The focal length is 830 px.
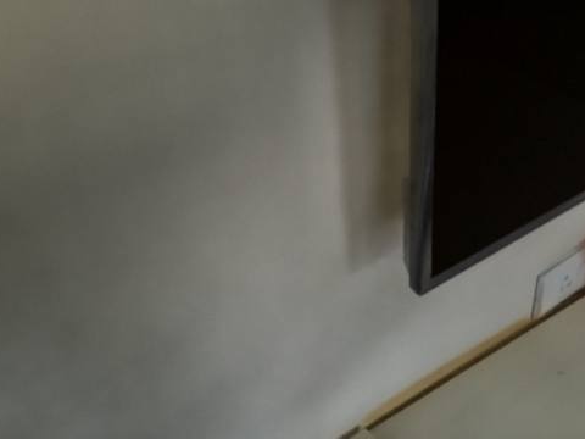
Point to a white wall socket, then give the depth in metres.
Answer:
(553, 289), 1.222 metres

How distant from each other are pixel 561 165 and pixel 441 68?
0.836 feet

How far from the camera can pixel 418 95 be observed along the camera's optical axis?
711mm

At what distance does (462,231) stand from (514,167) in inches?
3.27

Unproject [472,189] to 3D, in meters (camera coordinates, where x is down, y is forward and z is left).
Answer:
(-0.029, 0.817, -0.178)

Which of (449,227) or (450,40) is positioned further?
(449,227)

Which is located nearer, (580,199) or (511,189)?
(511,189)

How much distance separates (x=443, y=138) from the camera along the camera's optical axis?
0.751m

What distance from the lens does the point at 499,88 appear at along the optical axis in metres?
0.761

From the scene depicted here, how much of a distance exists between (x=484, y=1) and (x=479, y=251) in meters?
0.291

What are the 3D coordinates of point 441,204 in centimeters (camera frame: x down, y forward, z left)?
(-1.5, 80.0, -14.5)

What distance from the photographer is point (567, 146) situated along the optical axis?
876 millimetres

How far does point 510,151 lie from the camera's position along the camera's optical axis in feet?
2.694

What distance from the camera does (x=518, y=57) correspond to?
2.476ft

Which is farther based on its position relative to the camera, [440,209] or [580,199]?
[580,199]

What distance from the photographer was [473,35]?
70.5 cm

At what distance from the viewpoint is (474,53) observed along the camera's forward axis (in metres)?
0.717

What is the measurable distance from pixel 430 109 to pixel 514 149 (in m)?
0.146
